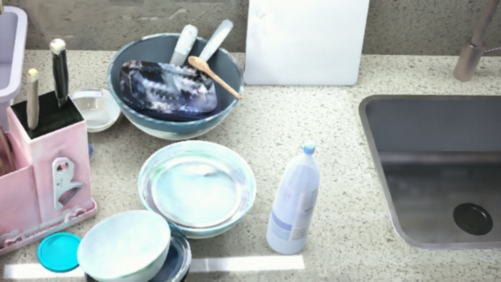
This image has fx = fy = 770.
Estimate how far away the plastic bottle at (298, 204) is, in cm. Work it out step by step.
Actual size ≈ 6.9 cm
Edge pixels: (274, 197), (314, 209)
Apparent size = sqrt((314 - 274)^2 + (209 - 197)^2) = 42 px
Distance = focal length * actual size / apparent size = 770 * 6.9 / 42 = 126.5 cm
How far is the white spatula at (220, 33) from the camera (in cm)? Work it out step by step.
Actual size ≈ 9.8 cm
Edge pixels: (202, 59), (230, 20)
Apparent size = sqrt((230 - 202)^2 + (59 - 20)^2) = 48 px
Distance = focal length * actual size / apparent size = 770 * 9.8 / 48 = 157.2 cm
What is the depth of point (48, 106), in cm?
122.0
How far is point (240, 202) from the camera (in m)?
1.359
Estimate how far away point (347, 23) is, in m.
1.613
